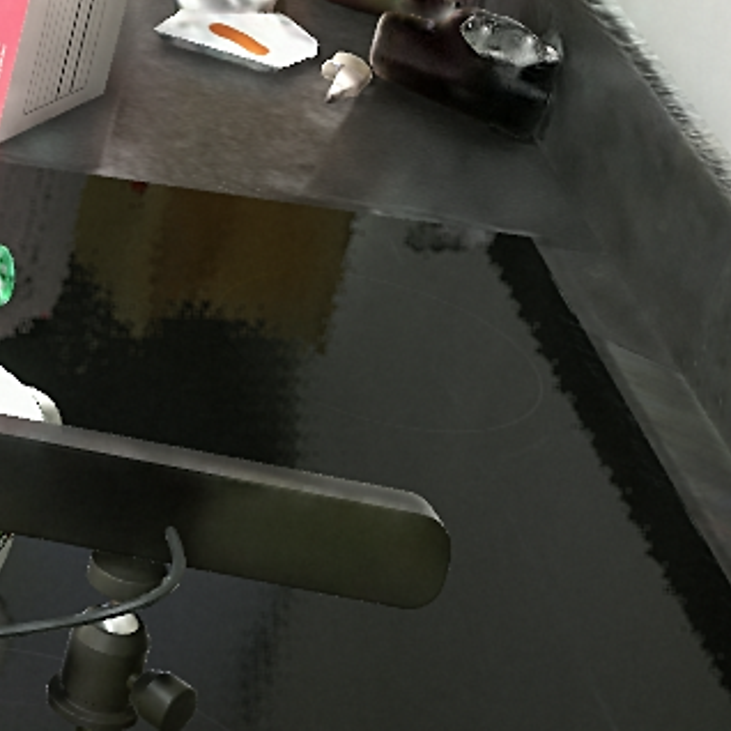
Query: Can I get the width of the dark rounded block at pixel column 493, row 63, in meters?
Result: 0.06 m
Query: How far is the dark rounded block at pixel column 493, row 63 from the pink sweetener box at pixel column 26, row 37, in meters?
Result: 0.32 m
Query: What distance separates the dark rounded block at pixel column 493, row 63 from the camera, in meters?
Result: 2.06 m
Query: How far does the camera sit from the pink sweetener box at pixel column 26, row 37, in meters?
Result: 1.91 m
